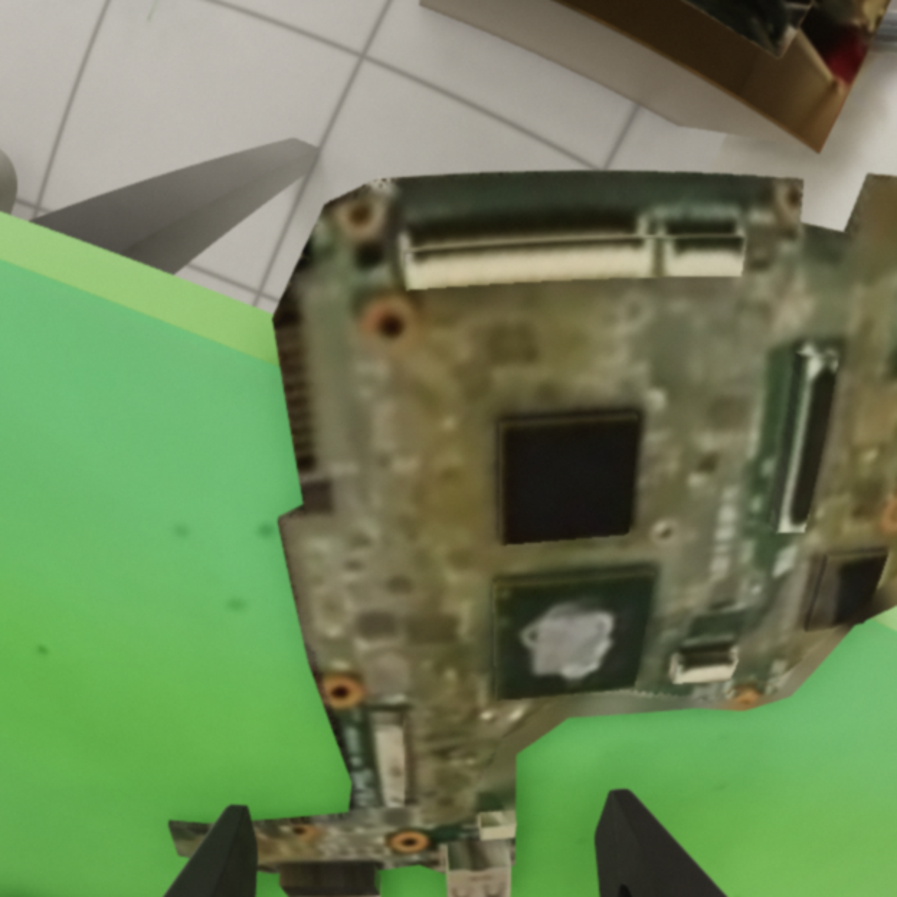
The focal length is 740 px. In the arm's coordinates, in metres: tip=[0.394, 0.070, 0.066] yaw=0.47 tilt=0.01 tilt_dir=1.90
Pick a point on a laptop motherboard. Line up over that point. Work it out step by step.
Laptop motherboard: at (591, 441)
Going straight down, the gripper lands at: (425, 776)
Error right in the picture ≈ 0.018 m
Error up in the picture ≈ 0.062 m
Picture right, in the arm's axes = (cos(yaw), sin(yaw)) = (cos(0.47), sin(0.47)) = (0.892, 0.453)
Picture up, in the arm's axes = (-sin(yaw), cos(yaw)) = (-0.453, 0.892)
Move = error right * picture right + error up * picture up = 0.018 * (0.892, 0.453) + 0.062 * (-0.453, 0.892) = (-0.012, 0.063) m
Goal = tip + move = (0.394, 0.070) + (-0.012, 0.063) = (0.382, 0.133) m
Length of the move = sqrt((-0.012)^2 + 0.063^2) = 0.064 m
Lined up before the move (within 0.02 m)? 0.064 >= 0.02, so no
